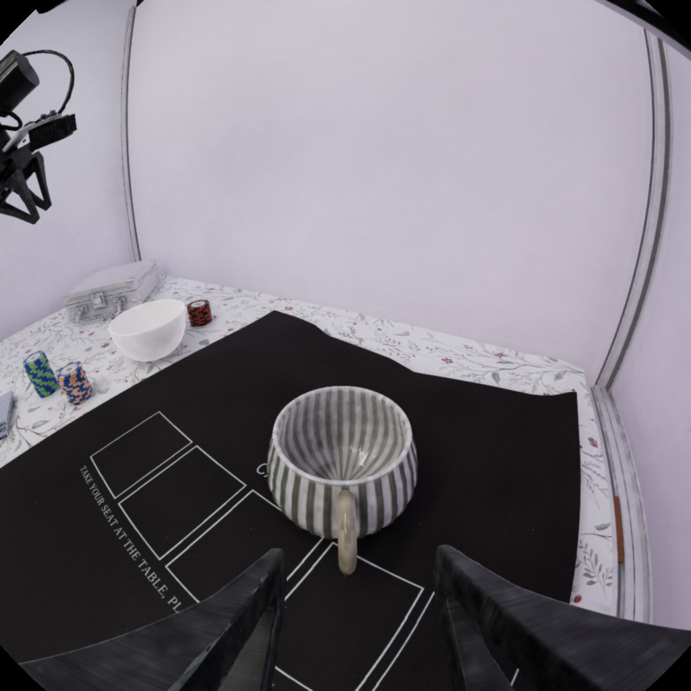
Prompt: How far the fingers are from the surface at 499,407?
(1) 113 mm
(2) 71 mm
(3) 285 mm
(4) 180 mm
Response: 3

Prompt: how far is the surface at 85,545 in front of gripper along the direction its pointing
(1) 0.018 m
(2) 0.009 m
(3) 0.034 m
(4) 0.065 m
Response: 4

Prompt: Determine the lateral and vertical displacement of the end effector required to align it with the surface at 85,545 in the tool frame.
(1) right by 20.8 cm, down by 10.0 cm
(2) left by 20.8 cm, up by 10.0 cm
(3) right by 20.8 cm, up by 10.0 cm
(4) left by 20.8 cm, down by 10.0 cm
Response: 4

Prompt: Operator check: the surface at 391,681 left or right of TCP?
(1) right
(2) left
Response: 1

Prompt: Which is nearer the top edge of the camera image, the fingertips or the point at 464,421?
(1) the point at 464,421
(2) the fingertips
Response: 1

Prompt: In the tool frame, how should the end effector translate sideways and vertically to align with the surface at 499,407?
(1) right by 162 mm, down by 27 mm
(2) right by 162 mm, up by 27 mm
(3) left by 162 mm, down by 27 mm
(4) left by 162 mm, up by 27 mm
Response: 1

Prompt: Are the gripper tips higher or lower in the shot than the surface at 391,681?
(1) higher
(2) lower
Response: 1

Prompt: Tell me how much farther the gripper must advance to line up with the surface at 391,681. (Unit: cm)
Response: 1.3 cm

